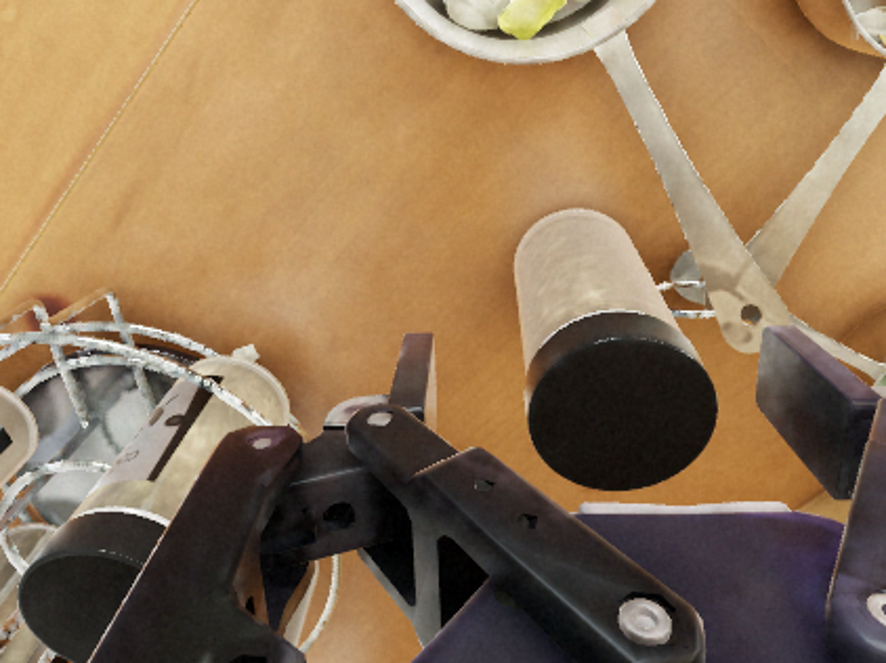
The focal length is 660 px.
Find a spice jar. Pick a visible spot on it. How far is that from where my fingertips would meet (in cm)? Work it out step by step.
Where the fingertips would meet: at (590, 348), depth ~ 16.8 cm
Spice jar: at (557, 292), depth ~ 17.6 cm
Forward = object depth - fingertip depth = 17.6 - 16.8 = 0.8 cm
Right of the fingertips ~ -0.7 cm
Down from the fingertips ~ -1.4 cm
Straight-line distance = sqrt(forward**2 + right**2 + down**2) = sqrt(0.8**2 + (-0.7)**2 + (-1.4)**2) = 1.8 cm
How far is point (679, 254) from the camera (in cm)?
23.4
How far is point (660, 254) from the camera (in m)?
0.234
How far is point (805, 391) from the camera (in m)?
0.135
